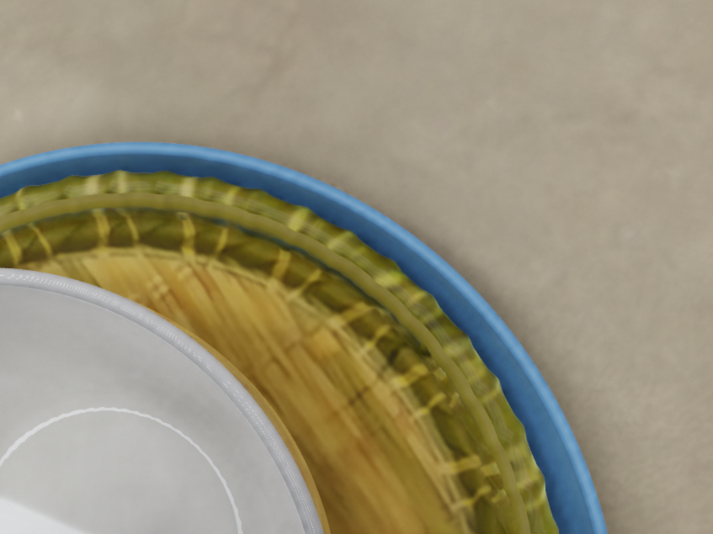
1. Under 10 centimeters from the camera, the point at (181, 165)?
no
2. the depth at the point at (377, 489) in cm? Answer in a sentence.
From where the picture was taken, the point at (377, 489) is about 19.5 centimeters away.
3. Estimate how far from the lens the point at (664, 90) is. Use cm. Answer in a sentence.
In this image, the depth of the point at (664, 90) is roughly 21.0 centimeters.
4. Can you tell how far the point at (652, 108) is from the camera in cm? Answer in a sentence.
The image puts the point at (652, 108) at a depth of 21.1 centimeters.
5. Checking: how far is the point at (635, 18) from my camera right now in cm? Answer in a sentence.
Looking through the camera, the point at (635, 18) is about 21.2 centimeters away.
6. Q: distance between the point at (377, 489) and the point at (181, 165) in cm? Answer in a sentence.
A straight line from the point at (377, 489) to the point at (181, 165) would be 8.0 centimeters long.
